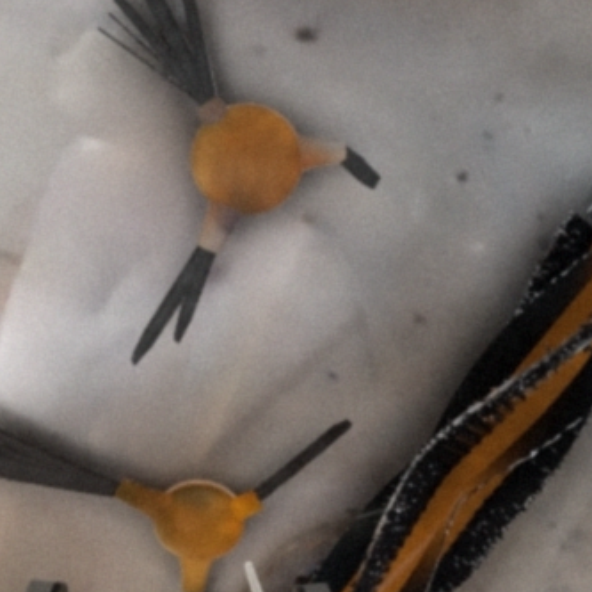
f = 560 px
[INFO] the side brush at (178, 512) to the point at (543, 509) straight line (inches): 4.5
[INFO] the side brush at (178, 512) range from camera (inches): 5.8
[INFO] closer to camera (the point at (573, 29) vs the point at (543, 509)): point at (573, 29)
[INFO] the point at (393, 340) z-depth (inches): 6.1
